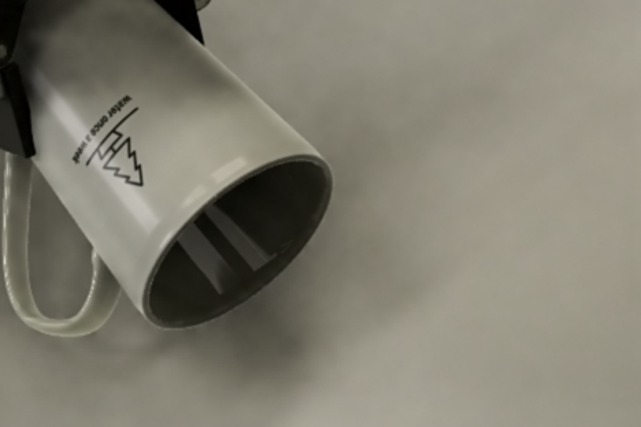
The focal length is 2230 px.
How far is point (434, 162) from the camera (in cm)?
87.4
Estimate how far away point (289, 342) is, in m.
0.83
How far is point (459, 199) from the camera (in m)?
0.86
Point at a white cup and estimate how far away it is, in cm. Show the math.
Pixel: (144, 188)
Endpoints: (6, 289), (219, 60)
Apparent size = √((219 − 6)² + (289 − 60)²) = 313 px
Physical size ≈ 11.7 cm
Distance = focal length × physical size / apparent size = 2230 × 11.7 / 313 = 83.4 cm
